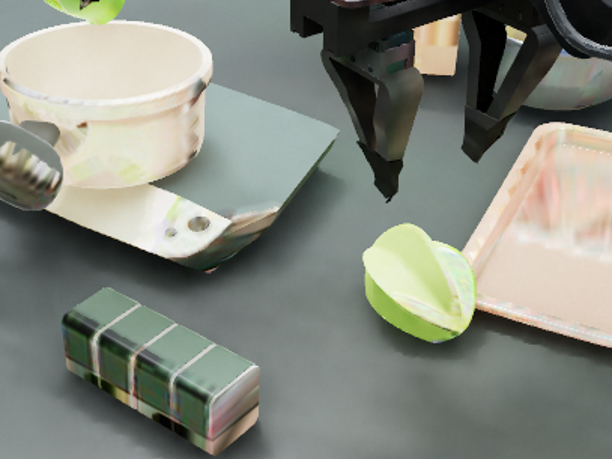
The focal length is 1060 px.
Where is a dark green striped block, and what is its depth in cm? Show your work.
Location: (211, 389)
Endpoints: (68, 311), (255, 422)
Span in the image = √((255 − 68)² + (422 − 311)²) = 217 px
Physical span ≈ 10.6 cm
Distance from the camera = focal length × physical span ÷ span in the image = 1060 × 10.6 ÷ 217 = 51.8 cm
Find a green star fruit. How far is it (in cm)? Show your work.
Location: (403, 289)
Endpoints: (363, 251), (472, 314)
Span in the image = √((472 − 363)² + (314 − 251)²) = 126 px
Physical span ≈ 6.8 cm
Distance from the camera = focal length × physical span ÷ span in the image = 1060 × 6.8 ÷ 126 = 57.2 cm
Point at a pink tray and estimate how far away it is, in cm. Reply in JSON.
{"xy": [566, 249], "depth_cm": 61.0}
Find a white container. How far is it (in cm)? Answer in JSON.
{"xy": [125, 80], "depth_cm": 67.0}
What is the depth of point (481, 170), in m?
0.682
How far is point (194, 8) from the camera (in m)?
0.890
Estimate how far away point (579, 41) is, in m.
0.365
